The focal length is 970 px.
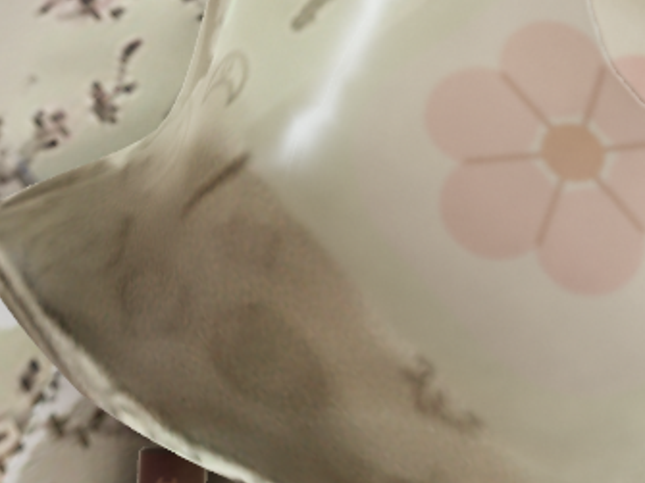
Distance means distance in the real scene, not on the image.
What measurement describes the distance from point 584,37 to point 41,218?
2.82 inches

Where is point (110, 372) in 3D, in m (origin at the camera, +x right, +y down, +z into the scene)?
(-0.025, 0.015, 0.110)

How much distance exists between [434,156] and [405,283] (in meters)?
0.015

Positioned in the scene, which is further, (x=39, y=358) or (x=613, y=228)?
(x=39, y=358)

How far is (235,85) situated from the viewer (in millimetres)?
115

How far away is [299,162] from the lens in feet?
0.346

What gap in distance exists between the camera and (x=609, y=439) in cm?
10.4

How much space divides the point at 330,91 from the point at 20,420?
75mm

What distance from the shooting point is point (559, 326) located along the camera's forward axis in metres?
0.106

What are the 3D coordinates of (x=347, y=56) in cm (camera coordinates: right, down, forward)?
(0.3, -2.1, 11.3)

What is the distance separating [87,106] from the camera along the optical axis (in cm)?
16.1

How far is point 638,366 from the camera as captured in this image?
0.345ft

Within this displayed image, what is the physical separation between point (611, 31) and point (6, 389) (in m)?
0.101

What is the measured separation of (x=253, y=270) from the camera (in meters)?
0.103

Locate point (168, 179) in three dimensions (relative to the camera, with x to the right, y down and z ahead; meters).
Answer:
(-0.019, -0.007, 0.116)

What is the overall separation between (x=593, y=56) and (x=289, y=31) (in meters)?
0.037

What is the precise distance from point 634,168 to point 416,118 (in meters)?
0.027

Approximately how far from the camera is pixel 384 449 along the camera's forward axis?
0.109 m

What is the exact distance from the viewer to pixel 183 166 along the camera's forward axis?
11.2cm
